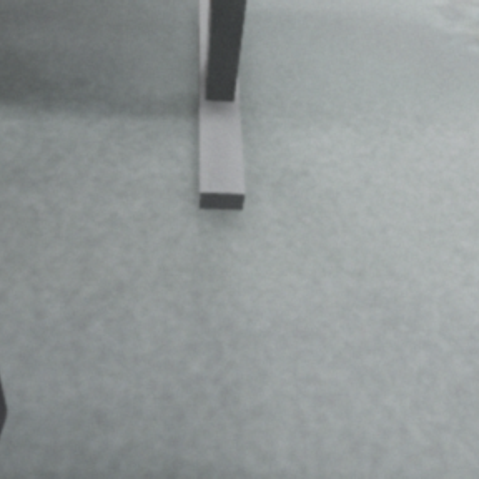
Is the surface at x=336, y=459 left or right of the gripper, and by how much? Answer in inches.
2.6 inches right
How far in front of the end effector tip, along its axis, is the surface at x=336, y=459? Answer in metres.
0.296 metres
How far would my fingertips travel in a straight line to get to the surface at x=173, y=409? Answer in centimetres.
43.1 centimetres
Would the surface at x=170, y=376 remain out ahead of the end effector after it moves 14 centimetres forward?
yes
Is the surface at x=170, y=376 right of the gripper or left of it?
left
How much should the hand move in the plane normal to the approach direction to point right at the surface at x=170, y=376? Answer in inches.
3.5 inches left, 10.3 inches down
